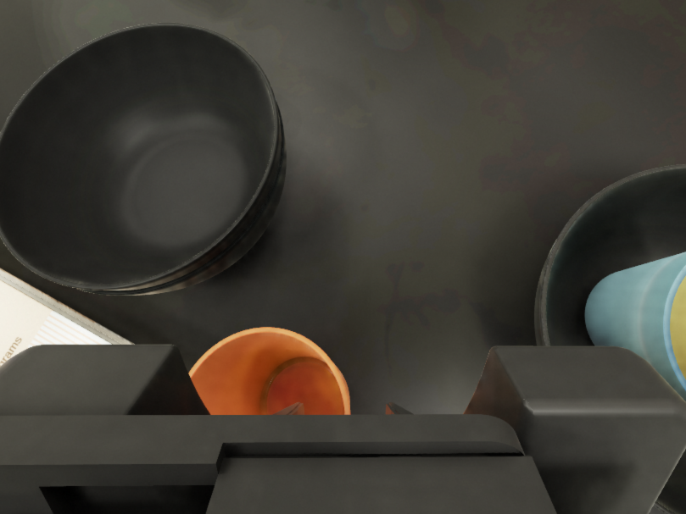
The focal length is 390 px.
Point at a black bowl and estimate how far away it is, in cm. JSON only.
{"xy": [109, 147], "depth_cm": 28.1}
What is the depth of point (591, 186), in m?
0.271
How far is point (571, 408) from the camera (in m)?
0.042
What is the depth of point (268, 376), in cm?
24.4
